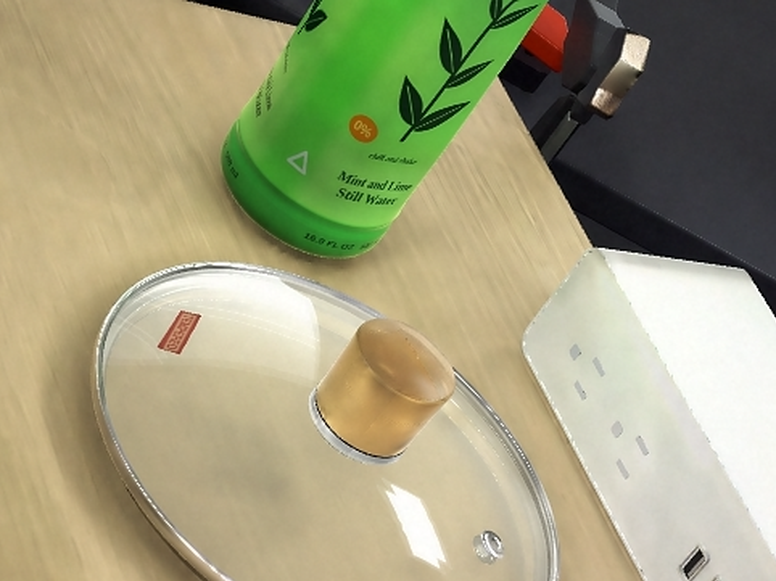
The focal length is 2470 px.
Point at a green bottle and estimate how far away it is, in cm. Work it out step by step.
Pixel: (383, 84)
Opposite edges: (291, 35), (447, 144)
Apparent span = sqrt((447 - 291)^2 + (144 - 35)^2) = 190 px
Actual span ≈ 6.6 cm
Depth = focal length * actual span / apparent span = 2470 * 6.6 / 190 = 85.8 cm
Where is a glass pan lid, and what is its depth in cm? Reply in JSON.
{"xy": [419, 562], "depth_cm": 75.8}
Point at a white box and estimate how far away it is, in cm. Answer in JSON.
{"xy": [725, 570], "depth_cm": 82.0}
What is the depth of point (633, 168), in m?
1.121
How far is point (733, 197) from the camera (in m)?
1.156
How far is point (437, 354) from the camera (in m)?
0.773
